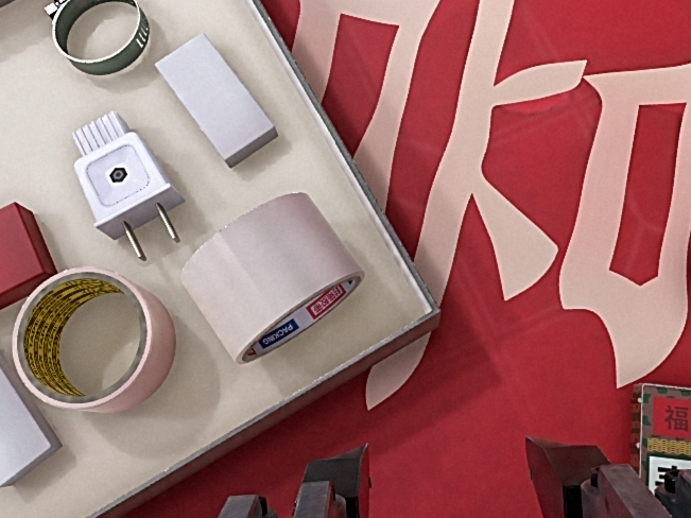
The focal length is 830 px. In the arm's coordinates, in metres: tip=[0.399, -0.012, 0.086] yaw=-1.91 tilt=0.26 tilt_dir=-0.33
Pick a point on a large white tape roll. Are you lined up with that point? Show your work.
Large white tape roll: at (268, 290)
Spot straight below the gripper: (436, 444)
Offset right in the image ≈ -0.051 m
Offset up in the image ≈ 0.051 m
Image right, in the arm's axes = (cos(yaw), sin(yaw)) = (cos(-1.91), sin(-1.91)) = (-0.333, -0.943)
Image up, in the arm's axes = (-sin(yaw), cos(yaw)) = (0.943, -0.333)
Move = offset right · image right + offset up · image up = -0.051 · (-0.333, -0.943) + 0.051 · (0.943, -0.333) = (0.065, 0.031) m
Target = tip + move = (0.399, -0.012) + (0.065, 0.031) = (0.464, 0.019) m
Distance to move = √(0.065² + 0.031²) = 0.072 m
Lined up (within 0.02 m)? 0.072 ≥ 0.02, so no
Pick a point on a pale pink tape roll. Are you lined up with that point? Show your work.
Pale pink tape roll: at (31, 327)
Spot straight below the gripper: (436, 444)
Offset right in the image ≈ -0.137 m
Offset up in the image ≈ 0.047 m
Image right, in the arm's axes = (cos(yaw), sin(yaw)) = (cos(-1.91), sin(-1.91)) = (-0.333, -0.943)
Image up, in the arm's axes = (-sin(yaw), cos(yaw)) = (0.943, -0.333)
Move = offset right · image right + offset up · image up = -0.137 · (-0.333, -0.943) + 0.047 · (0.943, -0.333) = (0.090, 0.114) m
Target = tip + move = (0.399, -0.012) + (0.090, 0.114) = (0.489, 0.102) m
Distance to move = √(0.090² + 0.114²) = 0.145 m
Lined up (within 0.02 m)? 0.145 ≥ 0.02, so no
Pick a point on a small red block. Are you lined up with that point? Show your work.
Small red block: at (1, 272)
Spot straight below the gripper: (436, 444)
Offset right in the image ≈ -0.155 m
Offset up in the image ≈ 0.069 m
Image right, in the arm's axes = (cos(yaw), sin(yaw)) = (cos(-1.91), sin(-1.91)) = (-0.333, -0.943)
Image up, in the arm's axes = (-sin(yaw), cos(yaw)) = (0.943, -0.333)
Move = offset right · image right + offset up · image up = -0.155 · (-0.333, -0.943) + 0.069 · (0.943, -0.333) = (0.117, 0.123) m
Target = tip + move = (0.399, -0.012) + (0.117, 0.123) = (0.516, 0.111) m
Distance to move = √(0.117² + 0.123²) = 0.170 m
Lined up (within 0.02 m)? 0.170 ≥ 0.02, so no
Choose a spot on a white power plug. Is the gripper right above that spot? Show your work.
White power plug: at (102, 169)
Spot straight below the gripper: (436, 444)
Offset right in the image ≈ -0.117 m
Offset up in the image ≈ 0.105 m
Image right, in the arm's axes = (cos(yaw), sin(yaw)) = (cos(-1.91), sin(-1.91)) = (-0.333, -0.943)
Image up, in the arm's axes = (-sin(yaw), cos(yaw)) = (0.943, -0.333)
Move = offset right · image right + offset up · image up = -0.117 · (-0.333, -0.943) + 0.105 · (0.943, -0.333) = (0.138, 0.075) m
Target = tip + move = (0.399, -0.012) + (0.138, 0.075) = (0.537, 0.063) m
Distance to move = √(0.138² + 0.075²) = 0.157 m
Lined up (within 0.02 m)? 0.157 ≥ 0.02, so no
